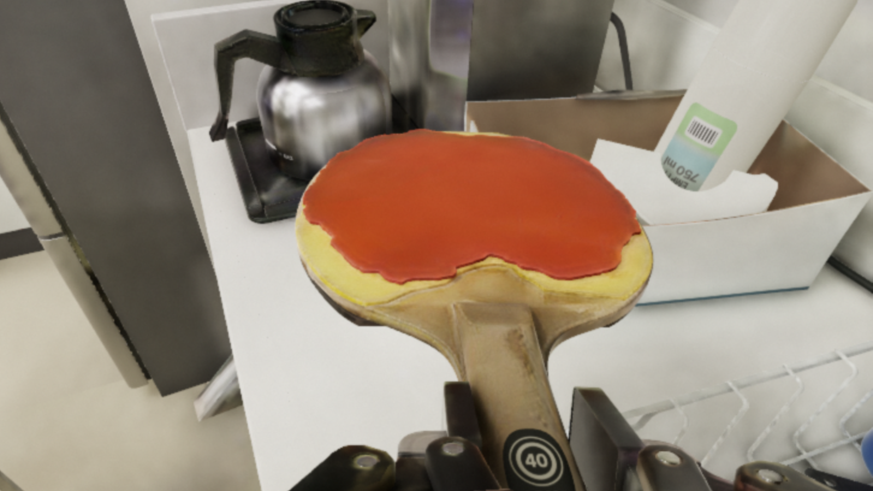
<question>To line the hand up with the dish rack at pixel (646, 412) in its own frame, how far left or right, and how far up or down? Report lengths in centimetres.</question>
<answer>Shift 12 cm to the right and 9 cm down.</answer>
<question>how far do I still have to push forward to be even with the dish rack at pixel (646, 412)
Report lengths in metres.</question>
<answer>Still 0.19 m.</answer>
